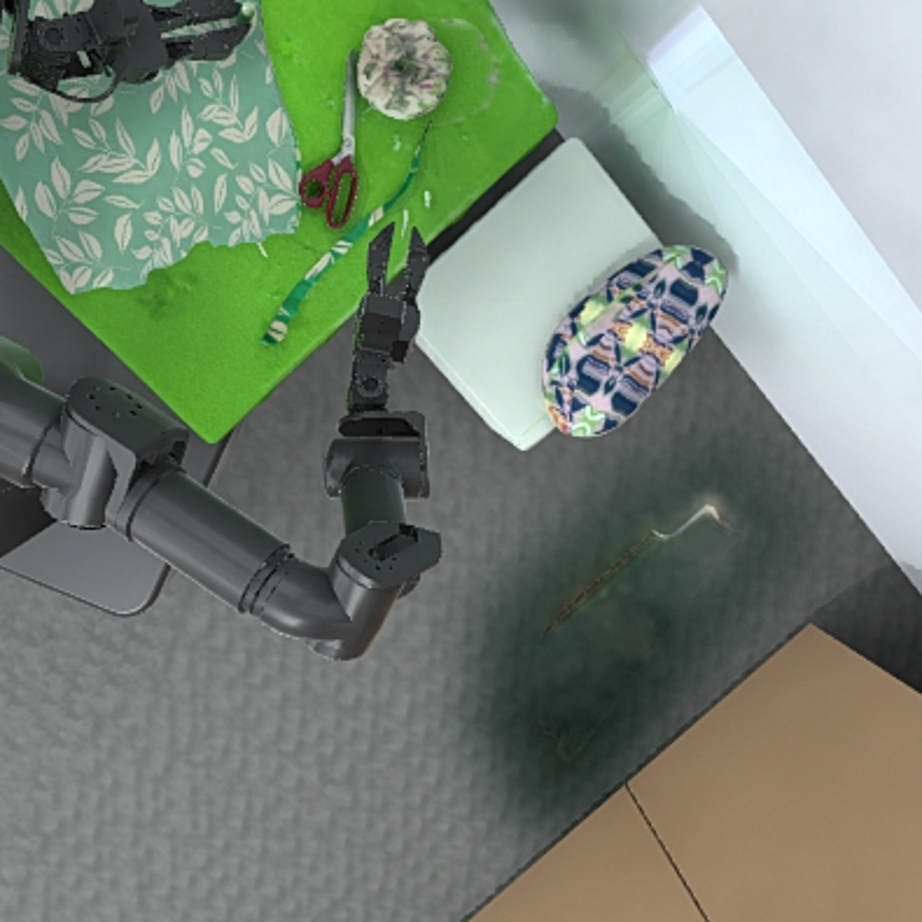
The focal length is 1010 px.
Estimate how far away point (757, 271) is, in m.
1.81
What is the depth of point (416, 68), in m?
1.34
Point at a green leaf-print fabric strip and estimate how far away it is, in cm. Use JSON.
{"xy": [281, 323], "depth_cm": 145.5}
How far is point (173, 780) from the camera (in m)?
2.37
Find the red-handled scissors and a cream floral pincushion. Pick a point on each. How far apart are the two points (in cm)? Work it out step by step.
Red-handled scissors: pixel (348, 138), depth ≈ 140.6 cm
Cream floral pincushion: pixel (416, 54), depth ≈ 135.1 cm
Difference across the image ≈ 13.3 cm
Depth difference = 140.6 − 135.1 = 5.5 cm
Total distance = √(difference across the image² + depth difference²) = √(13.3² + 5.5²) = 14.4 cm
